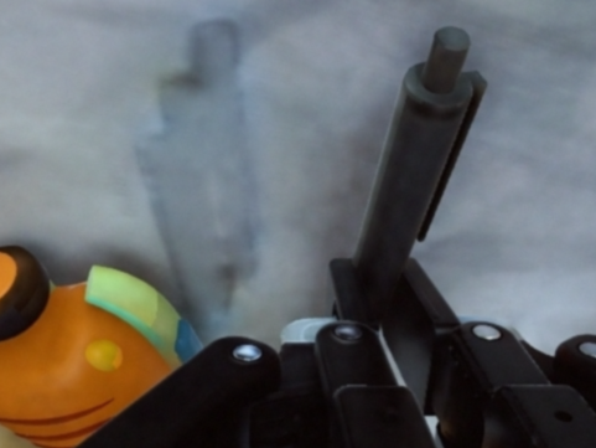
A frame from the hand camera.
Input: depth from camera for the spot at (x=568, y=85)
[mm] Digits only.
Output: 151
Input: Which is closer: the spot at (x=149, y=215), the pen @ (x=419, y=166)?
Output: pen @ (x=419, y=166)
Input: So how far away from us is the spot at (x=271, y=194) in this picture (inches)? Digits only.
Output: 6.9
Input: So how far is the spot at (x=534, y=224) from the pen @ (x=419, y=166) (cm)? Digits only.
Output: 7.9
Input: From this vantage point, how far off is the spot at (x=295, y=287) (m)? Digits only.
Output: 0.206
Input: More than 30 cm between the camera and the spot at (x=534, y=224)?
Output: no
